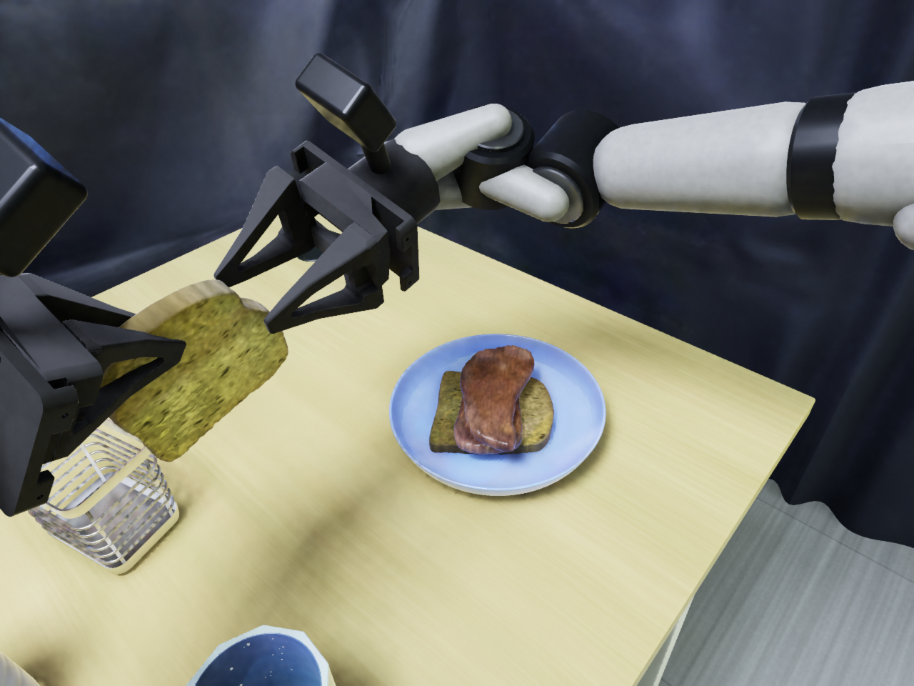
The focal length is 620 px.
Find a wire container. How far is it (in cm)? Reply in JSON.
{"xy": [138, 511], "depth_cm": 56.1}
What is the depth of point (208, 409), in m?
0.39
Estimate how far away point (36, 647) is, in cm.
47.3
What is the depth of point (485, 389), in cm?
59.7
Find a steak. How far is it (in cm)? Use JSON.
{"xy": [499, 381], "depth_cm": 60.3}
